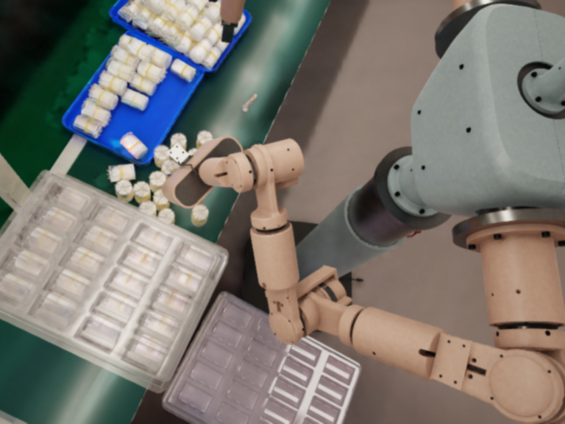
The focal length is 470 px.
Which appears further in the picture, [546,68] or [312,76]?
[312,76]

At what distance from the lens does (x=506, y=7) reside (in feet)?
2.273

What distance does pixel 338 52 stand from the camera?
92.09 inches

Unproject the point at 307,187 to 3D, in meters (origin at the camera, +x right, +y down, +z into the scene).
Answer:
(0.111, -0.109, 2.066)

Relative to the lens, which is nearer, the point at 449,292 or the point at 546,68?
the point at 546,68

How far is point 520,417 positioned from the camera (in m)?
0.566

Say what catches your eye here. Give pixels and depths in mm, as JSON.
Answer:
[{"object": "filled clear tray", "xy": [186, 232], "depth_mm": 1061}, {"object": "clear plastic tray", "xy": [109, 302], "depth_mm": 937}]

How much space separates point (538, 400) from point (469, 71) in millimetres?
438

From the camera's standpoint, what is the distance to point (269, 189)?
0.677 metres

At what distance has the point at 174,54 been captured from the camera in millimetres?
1265

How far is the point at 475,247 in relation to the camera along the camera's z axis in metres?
0.700

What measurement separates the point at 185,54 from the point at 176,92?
112mm

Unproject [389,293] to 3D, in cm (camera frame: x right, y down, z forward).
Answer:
(45.0, 34.3, 199.2)

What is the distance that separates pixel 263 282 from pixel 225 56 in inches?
31.14

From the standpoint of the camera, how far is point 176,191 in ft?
2.550

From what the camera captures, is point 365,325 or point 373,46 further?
point 373,46

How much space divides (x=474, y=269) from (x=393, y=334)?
1610mm

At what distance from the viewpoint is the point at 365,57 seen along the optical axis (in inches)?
93.14
